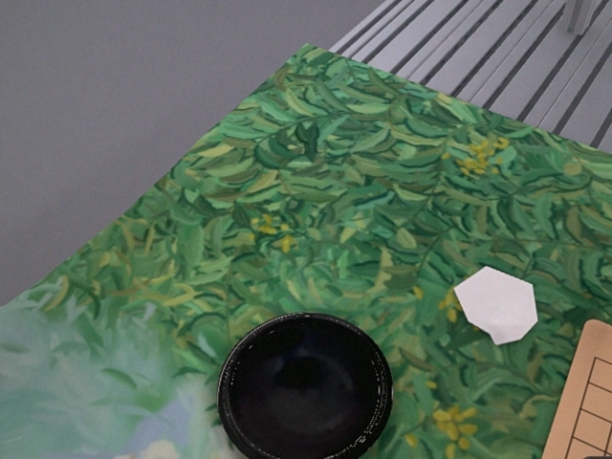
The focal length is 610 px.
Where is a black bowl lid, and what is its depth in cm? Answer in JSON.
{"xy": [326, 365], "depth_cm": 47.0}
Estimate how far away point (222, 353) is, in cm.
48.5
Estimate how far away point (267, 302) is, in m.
0.516
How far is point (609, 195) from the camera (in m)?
0.585
